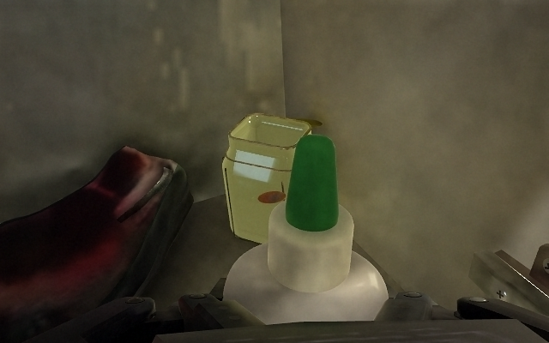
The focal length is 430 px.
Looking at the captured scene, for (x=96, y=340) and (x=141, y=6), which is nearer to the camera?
(x=96, y=340)

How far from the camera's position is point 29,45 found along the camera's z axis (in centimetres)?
26.9

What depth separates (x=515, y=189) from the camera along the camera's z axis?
179 millimetres

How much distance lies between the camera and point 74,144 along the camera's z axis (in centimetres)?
30.9

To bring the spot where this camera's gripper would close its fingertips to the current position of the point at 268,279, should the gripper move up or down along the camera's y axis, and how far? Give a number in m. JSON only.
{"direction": "up", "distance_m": 0.022}

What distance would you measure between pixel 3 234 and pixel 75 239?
39 mm

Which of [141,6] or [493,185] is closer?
[493,185]

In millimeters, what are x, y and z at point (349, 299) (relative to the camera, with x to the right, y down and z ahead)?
(23, 39, 131)

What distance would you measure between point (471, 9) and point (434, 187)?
0.090m

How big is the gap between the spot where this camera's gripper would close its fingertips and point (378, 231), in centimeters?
11.9

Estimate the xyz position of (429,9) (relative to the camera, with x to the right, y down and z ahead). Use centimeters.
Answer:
(7.0, -7.4, 19.5)

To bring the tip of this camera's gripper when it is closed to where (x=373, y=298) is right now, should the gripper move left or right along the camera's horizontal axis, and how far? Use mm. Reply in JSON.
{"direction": "right", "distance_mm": 21}

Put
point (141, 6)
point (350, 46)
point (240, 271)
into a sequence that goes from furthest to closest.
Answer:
point (141, 6), point (350, 46), point (240, 271)

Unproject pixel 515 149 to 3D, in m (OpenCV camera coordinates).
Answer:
(0.098, -0.009, 0.174)

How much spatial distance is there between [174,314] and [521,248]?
0.147 metres

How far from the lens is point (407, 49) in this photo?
216mm

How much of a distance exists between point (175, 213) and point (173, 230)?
0.014 metres

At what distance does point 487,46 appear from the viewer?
0.173 meters

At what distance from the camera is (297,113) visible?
1.159 ft

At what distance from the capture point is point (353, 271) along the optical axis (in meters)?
0.137

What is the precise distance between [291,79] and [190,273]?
0.554 ft

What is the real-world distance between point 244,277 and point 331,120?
0.187 metres

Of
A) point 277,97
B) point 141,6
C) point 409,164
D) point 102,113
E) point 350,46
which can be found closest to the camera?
point 409,164

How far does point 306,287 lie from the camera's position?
12.8cm

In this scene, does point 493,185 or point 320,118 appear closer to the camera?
point 493,185

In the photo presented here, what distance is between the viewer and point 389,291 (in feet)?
0.500

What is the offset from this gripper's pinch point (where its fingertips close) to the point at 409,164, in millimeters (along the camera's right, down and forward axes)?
(65, -59, 53)
